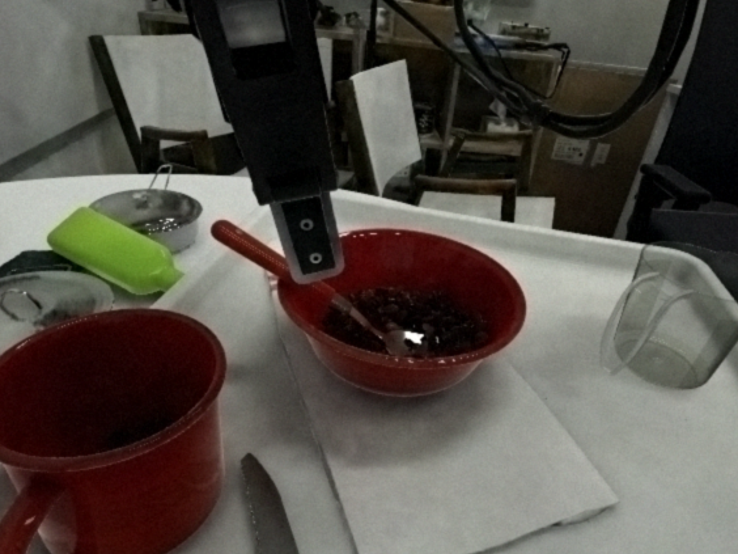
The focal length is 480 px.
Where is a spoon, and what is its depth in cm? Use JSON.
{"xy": [240, 240], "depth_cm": 29.6}
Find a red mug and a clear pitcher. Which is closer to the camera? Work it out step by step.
Red mug: at (49, 381), depth ≈ 22.0 cm
Clear pitcher: at (678, 313), depth ≈ 31.4 cm
Depths: 22.0 < 31.4
Closer: red mug
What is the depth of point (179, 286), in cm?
35.4
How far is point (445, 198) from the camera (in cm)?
158.2
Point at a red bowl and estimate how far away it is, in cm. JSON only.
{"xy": [461, 278], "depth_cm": 37.8}
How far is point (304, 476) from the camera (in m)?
0.258
